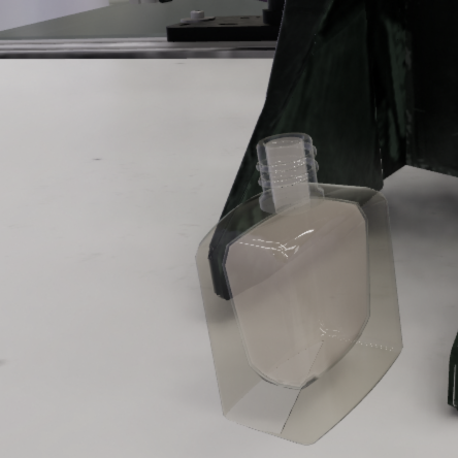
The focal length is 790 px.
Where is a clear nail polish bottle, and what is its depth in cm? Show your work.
Location: (325, 294)
Edges: (281, 134), (314, 443)
Apparent span = √((314 − 281)² + (443 − 134)²) = 311 px
Physical span ≈ 5.0 cm
Distance = focal length × physical span ÷ apparent span = 790 × 5.0 ÷ 311 = 12.7 cm
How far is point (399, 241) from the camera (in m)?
0.202
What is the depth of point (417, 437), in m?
0.127
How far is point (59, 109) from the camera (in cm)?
38.0
